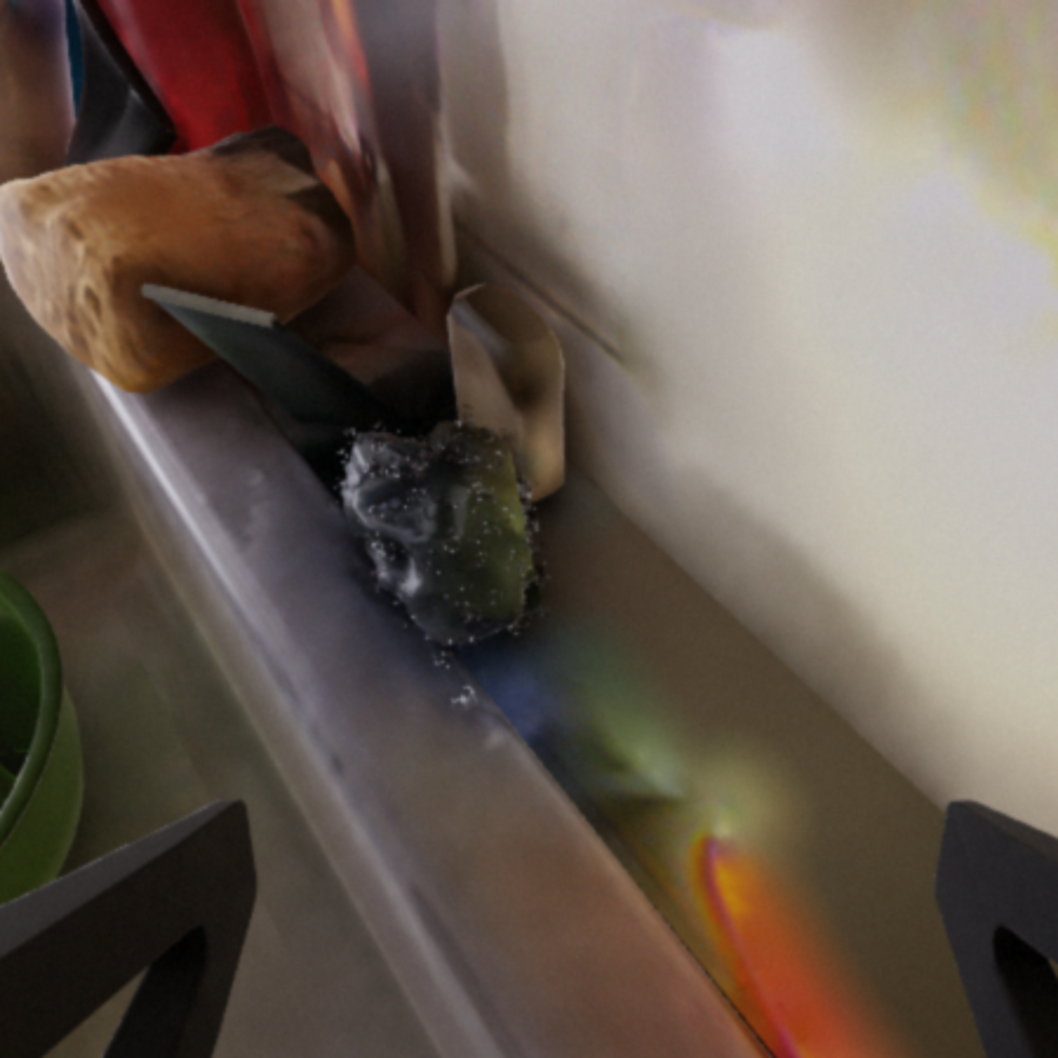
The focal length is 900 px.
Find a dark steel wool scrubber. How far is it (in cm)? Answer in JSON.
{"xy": [473, 527], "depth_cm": 21.6}
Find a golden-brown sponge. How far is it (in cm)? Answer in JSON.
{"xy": [255, 231], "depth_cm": 27.8}
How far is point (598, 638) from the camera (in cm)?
23.9
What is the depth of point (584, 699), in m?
0.23
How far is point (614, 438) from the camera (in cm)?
25.9
